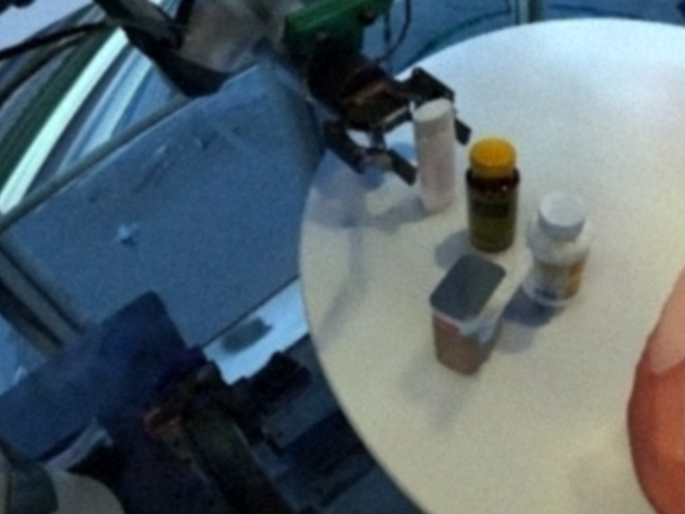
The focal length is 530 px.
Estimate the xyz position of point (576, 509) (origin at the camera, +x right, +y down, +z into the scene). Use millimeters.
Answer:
(164, 183, 324)

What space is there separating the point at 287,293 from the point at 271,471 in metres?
0.703

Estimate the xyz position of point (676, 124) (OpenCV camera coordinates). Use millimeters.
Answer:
(424, -171, 567)

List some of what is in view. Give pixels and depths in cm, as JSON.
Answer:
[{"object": "slim pale bottle", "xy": [439, 194], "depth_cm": 52.4}, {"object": "white pill bottle", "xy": [556, 267], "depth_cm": 39.8}]

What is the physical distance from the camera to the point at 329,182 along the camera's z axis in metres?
0.611

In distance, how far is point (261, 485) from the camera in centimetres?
45.7

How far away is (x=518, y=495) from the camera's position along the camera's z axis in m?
0.342

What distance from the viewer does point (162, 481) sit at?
0.462 meters

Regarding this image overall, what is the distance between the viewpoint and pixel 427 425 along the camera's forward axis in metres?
0.396

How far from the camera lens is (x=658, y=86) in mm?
626

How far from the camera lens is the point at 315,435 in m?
1.412

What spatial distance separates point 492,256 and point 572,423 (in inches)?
7.22

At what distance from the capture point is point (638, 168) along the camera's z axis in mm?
529

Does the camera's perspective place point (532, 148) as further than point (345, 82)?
Yes

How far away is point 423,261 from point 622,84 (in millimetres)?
420

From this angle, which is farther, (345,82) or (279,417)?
(279,417)

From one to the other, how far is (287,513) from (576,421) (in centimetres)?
26.1

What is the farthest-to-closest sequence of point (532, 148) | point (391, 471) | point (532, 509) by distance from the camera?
1. point (532, 148)
2. point (391, 471)
3. point (532, 509)
